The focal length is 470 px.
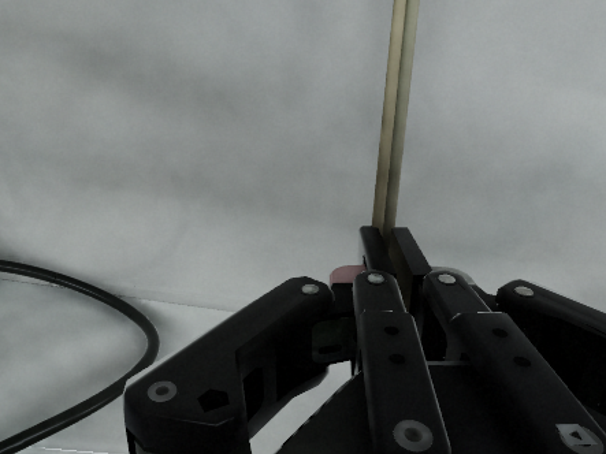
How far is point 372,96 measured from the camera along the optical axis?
8.97 inches

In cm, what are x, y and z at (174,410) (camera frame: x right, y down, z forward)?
(-2.3, 3.2, 8.3)

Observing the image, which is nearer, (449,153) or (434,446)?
(434,446)

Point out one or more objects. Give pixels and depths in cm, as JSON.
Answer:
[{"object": "wooden stirrer", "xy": [404, 69], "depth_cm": 14.2}]

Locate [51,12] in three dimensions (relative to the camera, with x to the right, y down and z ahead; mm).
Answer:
(-107, -91, 197)

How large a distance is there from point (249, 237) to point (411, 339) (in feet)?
0.680

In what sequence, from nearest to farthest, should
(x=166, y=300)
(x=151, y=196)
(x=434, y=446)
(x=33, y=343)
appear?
(x=434, y=446) < (x=151, y=196) < (x=33, y=343) < (x=166, y=300)

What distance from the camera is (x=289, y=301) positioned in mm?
117

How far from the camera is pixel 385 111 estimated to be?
14.9 centimetres

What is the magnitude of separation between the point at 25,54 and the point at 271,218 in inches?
5.88

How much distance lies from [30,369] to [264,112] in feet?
0.690

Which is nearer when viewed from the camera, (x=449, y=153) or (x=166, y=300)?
(x=449, y=153)

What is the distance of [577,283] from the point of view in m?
0.333

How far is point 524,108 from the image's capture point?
234mm

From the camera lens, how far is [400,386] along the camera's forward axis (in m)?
0.084

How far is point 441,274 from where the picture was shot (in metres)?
0.131

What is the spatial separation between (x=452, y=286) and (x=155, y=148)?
0.585 feet

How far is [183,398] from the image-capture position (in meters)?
0.086
